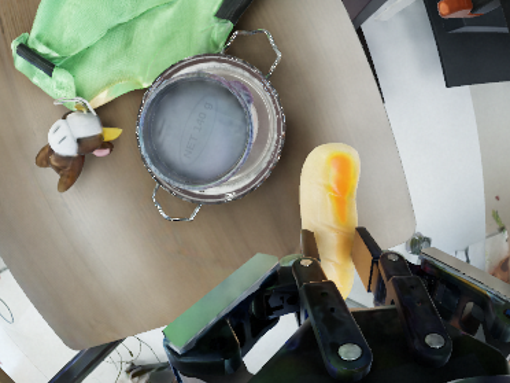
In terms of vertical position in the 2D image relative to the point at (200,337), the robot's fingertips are further up.
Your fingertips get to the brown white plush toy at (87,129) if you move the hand 173 millimetres to the left, 76 millimetres up and 41 millimetres forward.
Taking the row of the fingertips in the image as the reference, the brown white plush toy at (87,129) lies above it.
